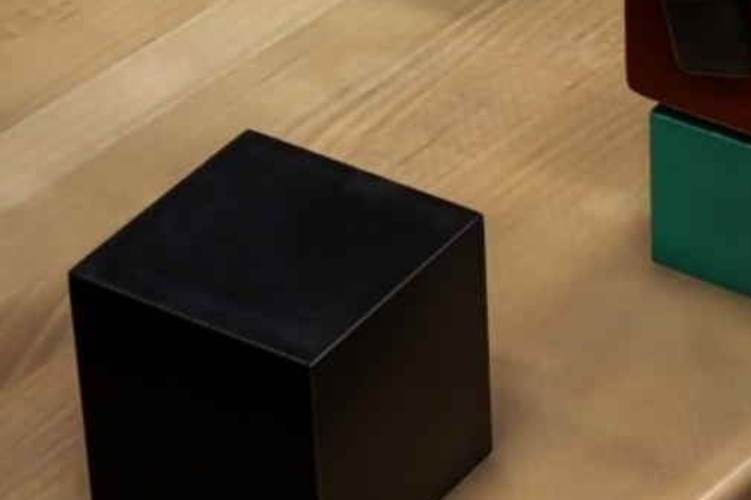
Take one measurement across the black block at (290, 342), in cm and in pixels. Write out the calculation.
Actual size: about 9.3 cm
Opposite edges: (74, 342), (489, 342)
Size in the image = 489 - 74 = 415 px
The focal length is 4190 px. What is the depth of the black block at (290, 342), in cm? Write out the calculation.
Depth = focal length * actual size / size in the image = 4190 * 9.3 / 415 = 93.9 cm
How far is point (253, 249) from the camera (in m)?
0.920
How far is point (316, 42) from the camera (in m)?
1.118
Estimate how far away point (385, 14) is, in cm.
113.0
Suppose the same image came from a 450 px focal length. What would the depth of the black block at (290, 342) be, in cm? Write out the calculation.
Depth = focal length * actual size / size in the image = 450 * 9.3 / 415 = 10.1 cm
